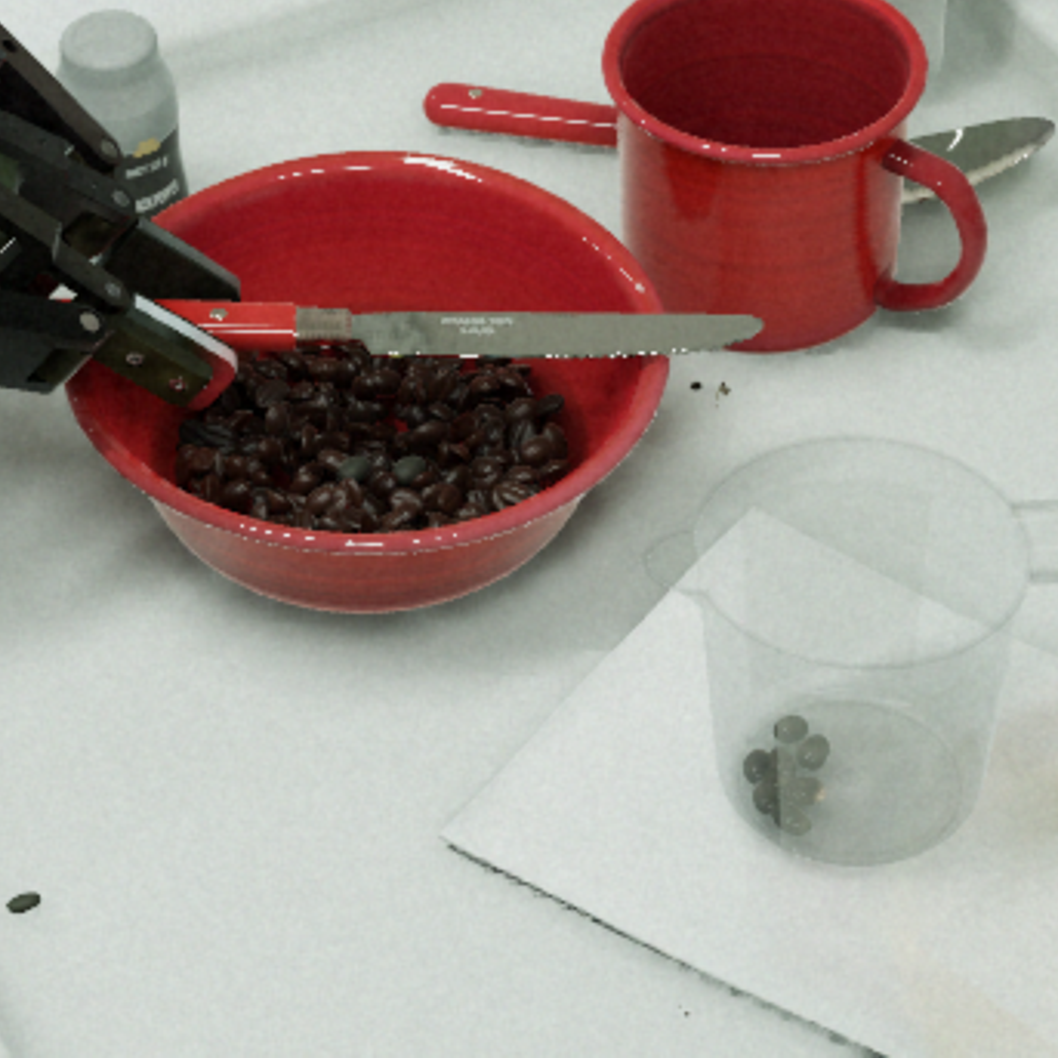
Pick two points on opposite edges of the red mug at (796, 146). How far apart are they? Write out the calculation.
Actual size ≈ 9.0 cm
Opposite edges: (620, 202), (912, 110)
Size in the image = sqrt((912 - 620)^2 + (202 - 110)^2) = 306 px
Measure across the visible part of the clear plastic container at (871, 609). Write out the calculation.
Actual size ≈ 9.2 cm
Opposite edges: (857, 435), (983, 785)
Size in the image = sqrt((983 - 857)^2 + (785 - 435)^2) = 372 px
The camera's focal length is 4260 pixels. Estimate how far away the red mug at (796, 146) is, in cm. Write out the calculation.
Depth = focal length * actual size / size in the image = 4260 * 9.0 / 306 = 125.3 cm
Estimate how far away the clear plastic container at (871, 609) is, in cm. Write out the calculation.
Depth = focal length * actual size / size in the image = 4260 * 9.2 / 372 = 105.4 cm
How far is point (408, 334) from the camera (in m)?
1.159
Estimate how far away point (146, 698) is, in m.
1.142
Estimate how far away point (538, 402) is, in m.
1.198
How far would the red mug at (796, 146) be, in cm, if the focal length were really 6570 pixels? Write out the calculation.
Depth = focal length * actual size / size in the image = 6570 * 9.0 / 306 = 193.2 cm
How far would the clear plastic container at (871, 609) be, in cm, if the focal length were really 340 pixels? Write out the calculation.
Depth = focal length * actual size / size in the image = 340 * 9.2 / 372 = 8.4 cm
